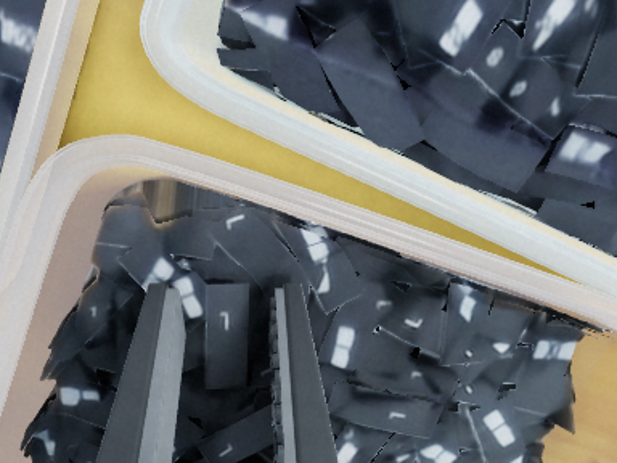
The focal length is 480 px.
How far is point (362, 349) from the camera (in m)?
0.13
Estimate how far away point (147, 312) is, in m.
0.11
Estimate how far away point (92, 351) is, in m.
0.14
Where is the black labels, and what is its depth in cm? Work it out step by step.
Pixel: (516, 356)
Endpoints: (455, 428), (505, 291)
Apparent span = sqrt((505 - 455)**2 + (428 - 291)**2) = 146 px
True span ~ 4.3 cm
Distance = focal length * true span / apparent span = 480 * 4.3 / 146 = 14.1 cm
